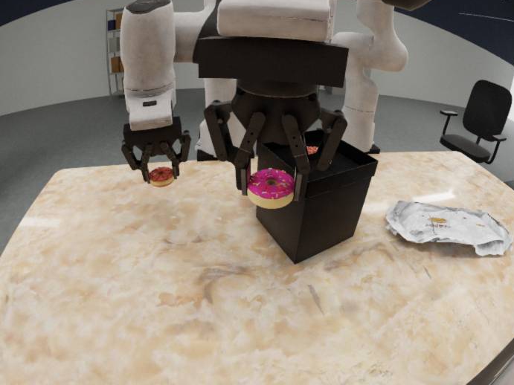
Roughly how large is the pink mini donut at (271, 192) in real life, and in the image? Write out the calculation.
True span ≈ 4.9 cm
Edge pixels: (247, 188), (293, 188)
Span in pixels = 293 - 247 = 46 px
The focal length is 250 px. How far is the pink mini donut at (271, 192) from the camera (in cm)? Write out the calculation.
Depth = focal length * true span / span in pixels = 250 * 4.9 / 46 = 26.6 cm
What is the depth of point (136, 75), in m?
0.308
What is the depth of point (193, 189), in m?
0.587
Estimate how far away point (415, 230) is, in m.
0.482
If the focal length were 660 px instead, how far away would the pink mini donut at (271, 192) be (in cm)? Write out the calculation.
Depth = focal length * true span / span in pixels = 660 * 4.9 / 46 = 70.3 cm
